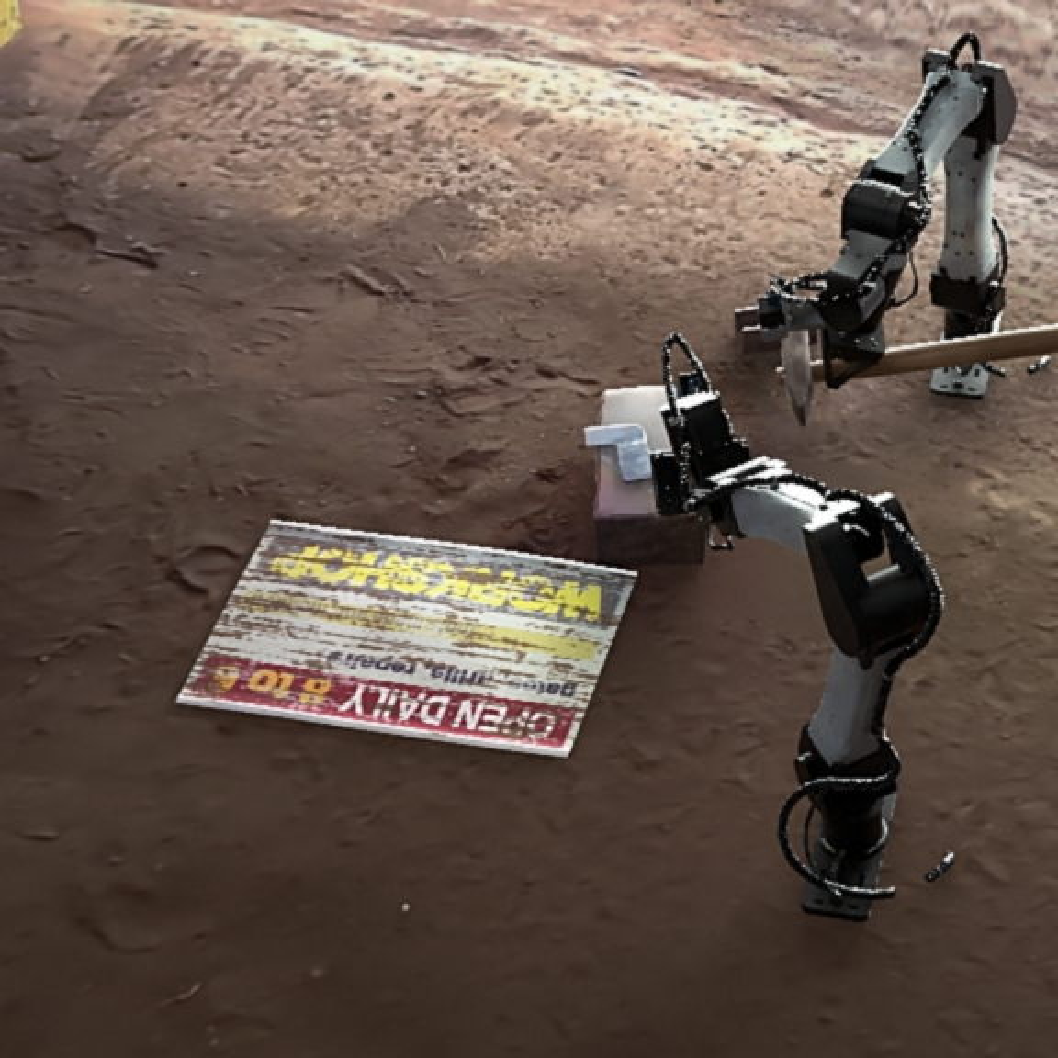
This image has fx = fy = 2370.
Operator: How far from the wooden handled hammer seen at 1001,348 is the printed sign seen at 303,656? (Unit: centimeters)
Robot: About 88 centimetres
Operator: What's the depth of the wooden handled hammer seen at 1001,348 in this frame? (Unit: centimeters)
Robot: About 276 centimetres
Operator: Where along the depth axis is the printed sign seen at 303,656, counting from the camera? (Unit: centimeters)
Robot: About 266 centimetres
